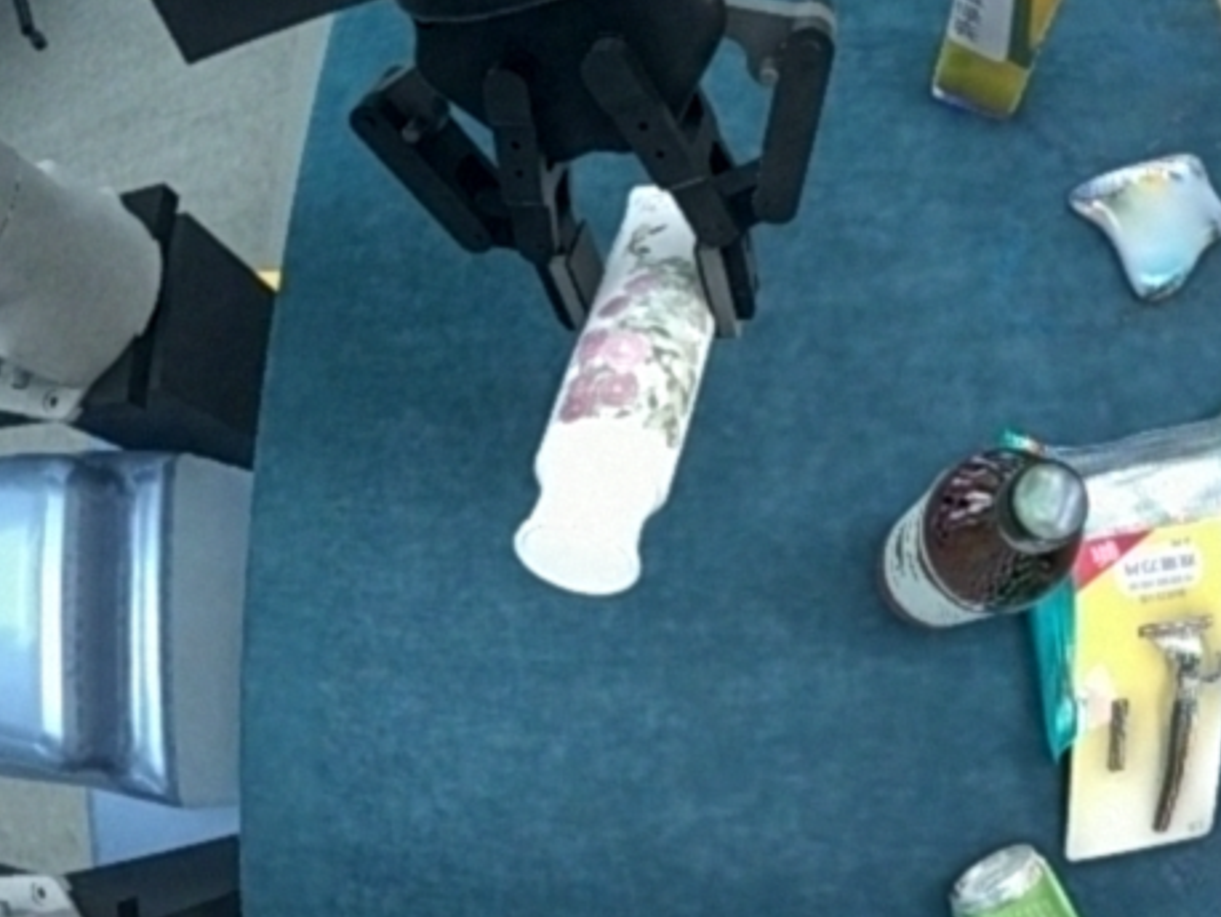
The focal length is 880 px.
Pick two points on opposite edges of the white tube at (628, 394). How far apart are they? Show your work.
Physical size: about 3.6 cm
Opposite edges: (567, 373), (689, 415)
Size in pixels = sqrt((689 - 567)^2 + (415 - 373)^2) = 129 px
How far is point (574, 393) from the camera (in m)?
0.23
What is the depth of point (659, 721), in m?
0.45
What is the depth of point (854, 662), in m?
0.45
